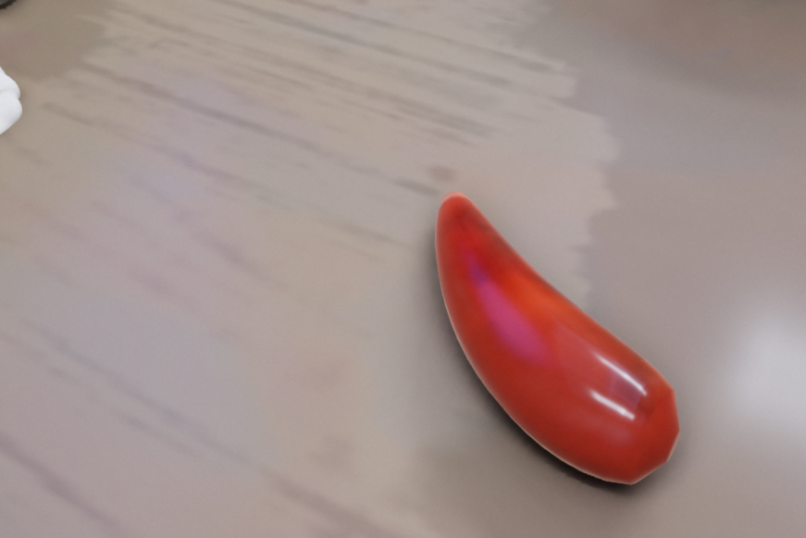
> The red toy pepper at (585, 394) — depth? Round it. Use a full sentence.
The distance from the camera to the red toy pepper at (585, 394) comes out to 0.18 meters.
